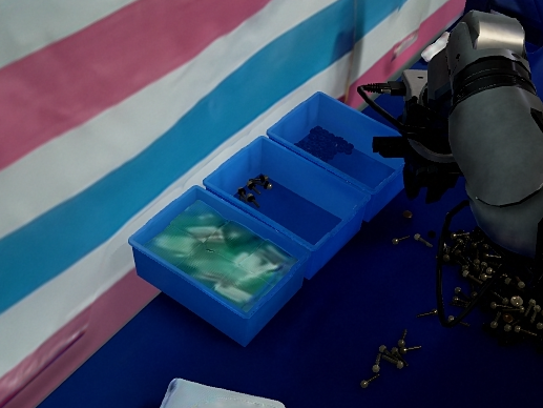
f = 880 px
**Question:** Estimate the camera's range to the blue bin at (205, 300).
[A] 26.8 cm
[B] 45.2 cm
[C] 76.2 cm
[D] 128.4 cm
**Answer:** C

**Question:** Where along the depth axis is the spot at (324, 36), counting from the camera?
[A] 97.4 cm
[B] 49.9 cm
[C] 25.6 cm
[D] 190.1 cm
**Answer:** A

**Question:** I want to know how far the spot at (15, 148) is from the camera.
[A] 16.8 cm
[B] 66.0 cm
[C] 131.1 cm
[D] 33.3 cm
**Answer:** B

**Question:** Estimate the camera's range to the spot at (513, 248).
[A] 233.8 cm
[B] 115.6 cm
[C] 28.3 cm
[D] 57.2 cm
**Answer:** D

**Question:** Determine whether the spot at (192, 220) or the spot at (463, 32) is closer to the camera.
[A] the spot at (192, 220)
[B] the spot at (463, 32)
**Answer:** B

**Question:** Which is closer to where the photo was taken from, the spot at (396, 9) or the spot at (188, 302)?
[A] the spot at (396, 9)
[B] the spot at (188, 302)
**Answer:** B

**Question:** How far are the spot at (15, 148) and the blue bin at (205, 300) from each other?
[A] 30.1 cm
[B] 43.5 cm
[C] 20.8 cm
[D] 14.4 cm
**Answer:** C

